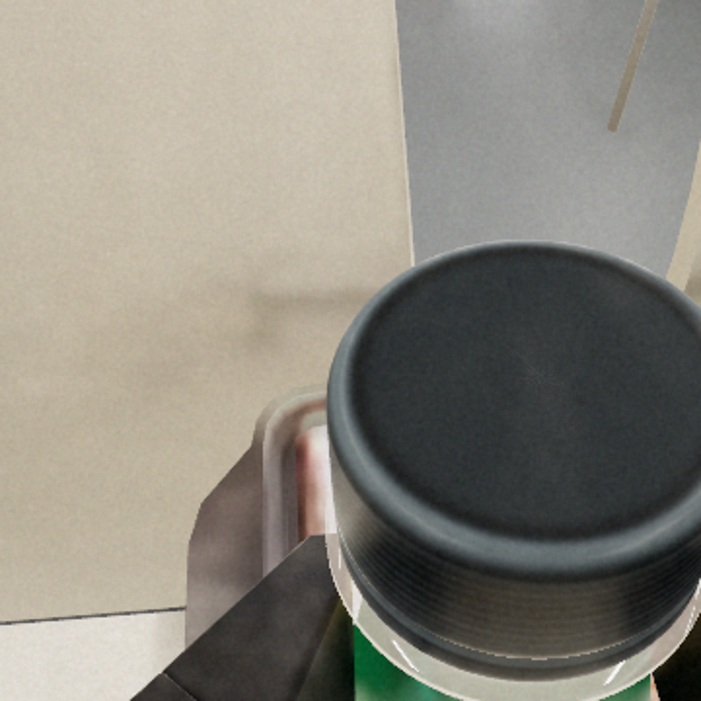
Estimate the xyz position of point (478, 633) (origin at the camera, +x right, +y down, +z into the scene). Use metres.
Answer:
(0.009, 0.020, 0.071)

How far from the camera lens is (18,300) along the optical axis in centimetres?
62.1

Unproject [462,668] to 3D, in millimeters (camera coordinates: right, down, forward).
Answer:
(8, 24, 76)

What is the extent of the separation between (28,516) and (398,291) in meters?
0.737

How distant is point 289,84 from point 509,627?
0.501m

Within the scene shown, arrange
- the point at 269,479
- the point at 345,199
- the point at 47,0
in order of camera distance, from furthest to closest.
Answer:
the point at 345,199, the point at 47,0, the point at 269,479

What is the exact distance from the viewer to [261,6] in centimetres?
52.2

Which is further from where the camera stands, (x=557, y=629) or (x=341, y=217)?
(x=341, y=217)

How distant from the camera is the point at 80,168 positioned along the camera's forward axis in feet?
1.870

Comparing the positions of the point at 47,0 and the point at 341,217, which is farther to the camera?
the point at 341,217

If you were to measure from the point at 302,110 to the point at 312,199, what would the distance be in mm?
53

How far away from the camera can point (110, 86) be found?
54.4 centimetres

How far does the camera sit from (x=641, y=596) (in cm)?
6.8

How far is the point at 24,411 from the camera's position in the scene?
0.690m

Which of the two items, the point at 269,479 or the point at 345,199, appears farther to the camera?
the point at 345,199

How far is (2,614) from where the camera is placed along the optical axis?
0.758m

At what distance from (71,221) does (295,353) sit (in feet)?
0.531

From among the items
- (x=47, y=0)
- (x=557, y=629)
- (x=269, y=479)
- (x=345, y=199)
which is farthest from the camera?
(x=345, y=199)

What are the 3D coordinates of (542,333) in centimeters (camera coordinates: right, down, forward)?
(1.4, -0.1, 7.5)

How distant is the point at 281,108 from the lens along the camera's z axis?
1.810 feet

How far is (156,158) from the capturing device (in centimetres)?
57.0

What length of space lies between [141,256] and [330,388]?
0.551 meters

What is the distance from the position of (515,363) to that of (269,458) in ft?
1.176
